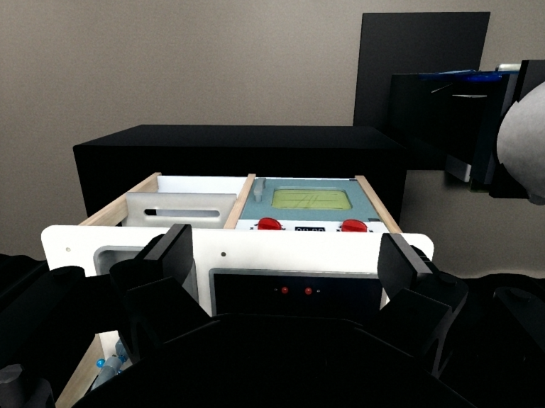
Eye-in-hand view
Q1. i need the depth for the point at <211, 129>
[A] 29.6 cm
[B] 111.0 cm
[C] 57.3 cm
A1. B

Q2. i need the depth for the point at <528, 365>
[A] 8.1 cm
[B] 4.5 cm
A2. A

Q3. i need the depth for the point at <62, 365>
[A] 13.4 cm
[B] 9.3 cm
A3. B

Q4. i need the depth for the point at <164, 176>
[A] 84.2 cm
[B] 157.2 cm
A4. A

Q5. i need the depth for the point at <429, 176>
[A] 62.1 cm
[B] 125.8 cm
A5. B

